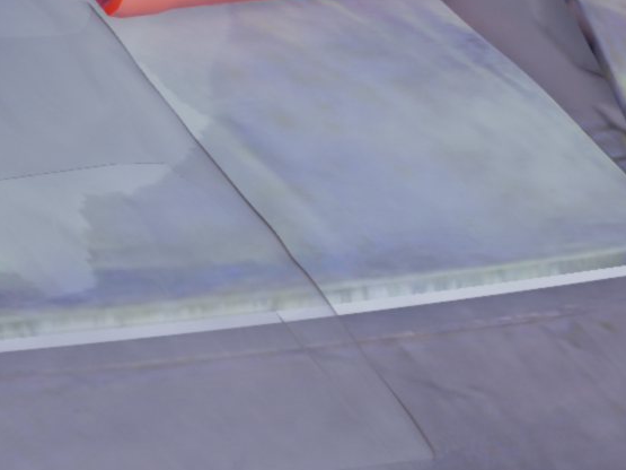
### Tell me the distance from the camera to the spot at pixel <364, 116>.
63.6 cm

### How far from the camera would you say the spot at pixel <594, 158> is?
65.0 cm

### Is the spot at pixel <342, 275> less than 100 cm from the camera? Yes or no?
yes

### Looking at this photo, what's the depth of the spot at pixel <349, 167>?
61.3 cm

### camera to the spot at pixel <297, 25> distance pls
66.6 cm

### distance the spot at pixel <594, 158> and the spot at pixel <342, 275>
10.4 cm

